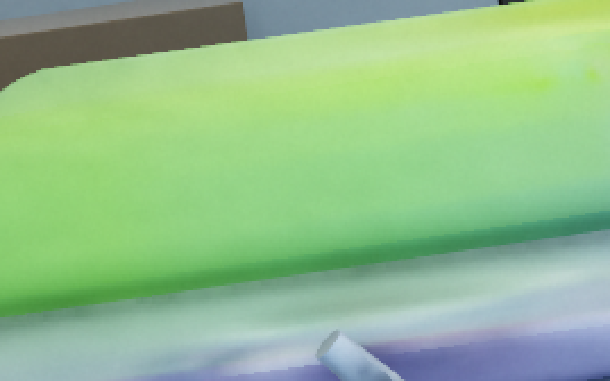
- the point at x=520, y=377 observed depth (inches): 9.6
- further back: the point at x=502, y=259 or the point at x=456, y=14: point at x=456, y=14
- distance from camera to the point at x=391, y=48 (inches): 12.8
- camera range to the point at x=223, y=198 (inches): 11.3
